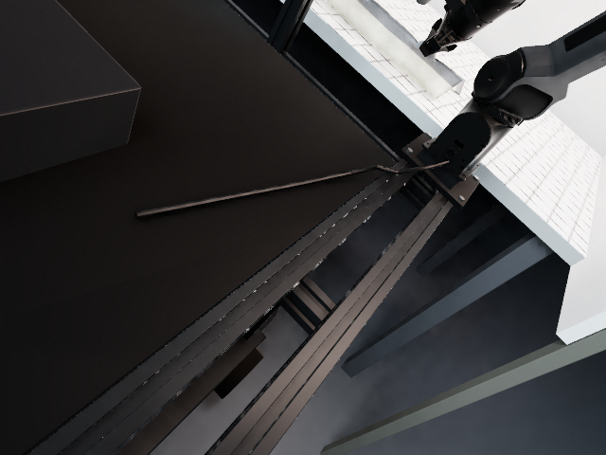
How far is the off-white cloth located at (401, 53) from me, looking through this camera? (in cm) Reply in plain English.
The camera is 81.8 cm from the off-white cloth located at (401, 53).
At what distance from the camera does the spot at (12, 198) appear? (in cm) Reply in plain English.
32.0 cm from the camera.
Which is nearer to the camera, would you say: the spot at (414, 303) or the spot at (97, 294)? Reply in plain English.
The nearer one is the spot at (97, 294).
From where this photo was taken, how far away is the spot at (357, 3)? (in cm) Reply in plain English.
About 81.1 cm.
